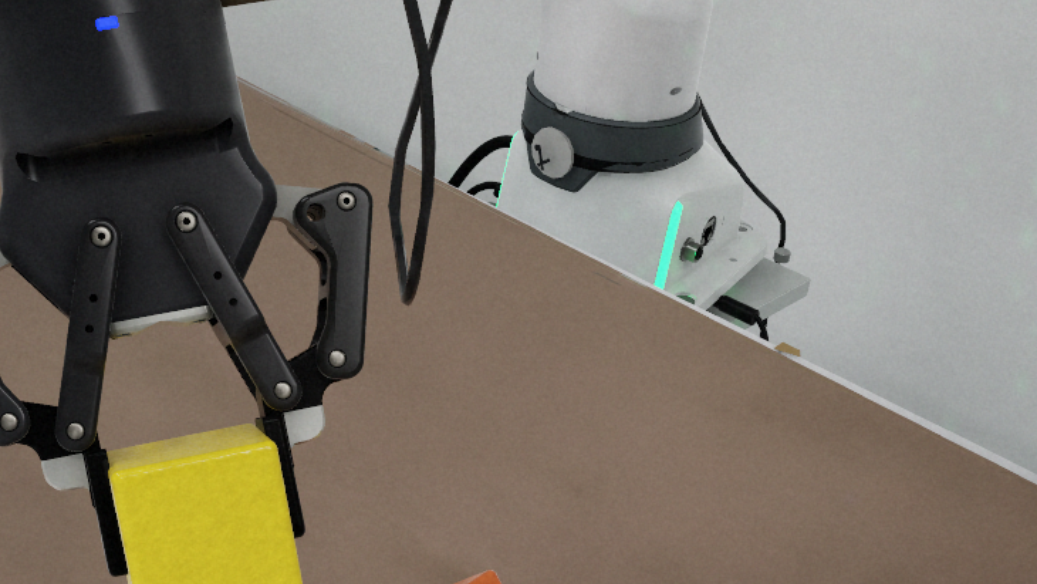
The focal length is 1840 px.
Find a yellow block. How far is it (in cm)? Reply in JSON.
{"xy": [178, 520], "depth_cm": 53.2}
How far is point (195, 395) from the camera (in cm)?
93.7
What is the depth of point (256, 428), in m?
0.567
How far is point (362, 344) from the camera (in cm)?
55.5
